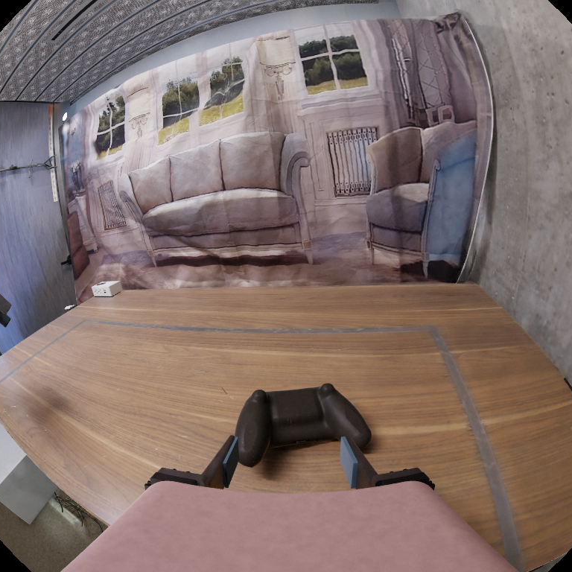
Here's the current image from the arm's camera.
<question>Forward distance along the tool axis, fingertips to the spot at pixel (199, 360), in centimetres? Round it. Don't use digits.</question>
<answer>thirty-one centimetres</answer>
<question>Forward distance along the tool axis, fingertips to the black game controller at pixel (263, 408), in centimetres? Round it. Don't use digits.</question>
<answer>twelve centimetres</answer>
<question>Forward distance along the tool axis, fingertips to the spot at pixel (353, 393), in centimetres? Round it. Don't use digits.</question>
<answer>twenty centimetres</answer>
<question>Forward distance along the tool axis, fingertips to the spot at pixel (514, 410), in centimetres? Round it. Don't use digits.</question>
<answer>nine centimetres</answer>
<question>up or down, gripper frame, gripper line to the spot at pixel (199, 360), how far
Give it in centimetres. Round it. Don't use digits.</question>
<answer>up by two centimetres</answer>
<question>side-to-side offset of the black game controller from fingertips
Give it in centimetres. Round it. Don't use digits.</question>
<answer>left by three centimetres</answer>
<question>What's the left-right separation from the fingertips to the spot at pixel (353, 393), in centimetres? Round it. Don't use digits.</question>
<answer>right by ten centimetres</answer>
